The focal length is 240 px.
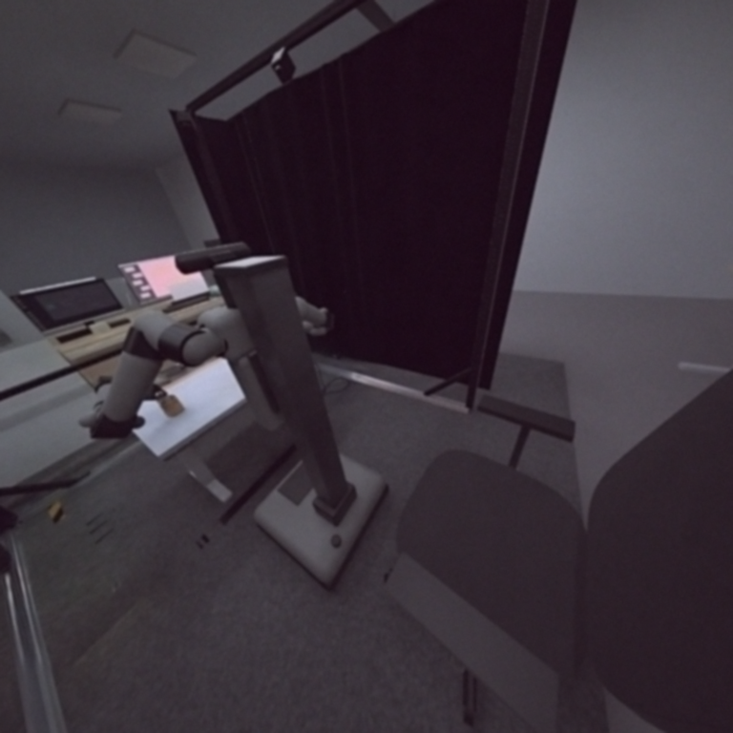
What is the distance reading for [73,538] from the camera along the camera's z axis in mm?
1264

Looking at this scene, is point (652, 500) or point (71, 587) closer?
point (652, 500)

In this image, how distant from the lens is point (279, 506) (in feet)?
3.593

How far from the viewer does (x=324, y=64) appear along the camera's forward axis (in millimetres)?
1336

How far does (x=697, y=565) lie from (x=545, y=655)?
0.371 meters

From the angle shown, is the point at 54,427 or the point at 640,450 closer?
the point at 640,450

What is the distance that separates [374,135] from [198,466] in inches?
85.62

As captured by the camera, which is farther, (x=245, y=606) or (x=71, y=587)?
(x=71, y=587)

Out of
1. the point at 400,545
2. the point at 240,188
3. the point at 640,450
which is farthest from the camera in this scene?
the point at 240,188

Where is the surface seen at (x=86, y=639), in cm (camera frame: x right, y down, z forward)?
(-110.8, 108.1, 93.0)

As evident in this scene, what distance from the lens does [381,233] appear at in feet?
5.457

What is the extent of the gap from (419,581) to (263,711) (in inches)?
34.06

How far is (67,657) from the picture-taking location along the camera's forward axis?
89.6 centimetres

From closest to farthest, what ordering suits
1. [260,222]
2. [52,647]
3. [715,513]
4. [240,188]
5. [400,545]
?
1. [715,513]
2. [400,545]
3. [52,647]
4. [240,188]
5. [260,222]

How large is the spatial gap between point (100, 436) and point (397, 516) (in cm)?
116.1

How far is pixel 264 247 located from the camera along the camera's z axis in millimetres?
2369

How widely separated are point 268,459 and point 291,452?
150 mm

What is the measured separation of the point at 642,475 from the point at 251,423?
6.678 ft

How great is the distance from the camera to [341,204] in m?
1.698

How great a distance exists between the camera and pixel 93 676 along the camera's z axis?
84.9 cm

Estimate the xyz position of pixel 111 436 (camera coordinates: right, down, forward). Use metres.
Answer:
(-0.626, 0.172, 0.577)

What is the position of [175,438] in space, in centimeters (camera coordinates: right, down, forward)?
(-76.5, 28.8, 94.0)

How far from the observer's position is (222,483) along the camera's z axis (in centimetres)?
144.4
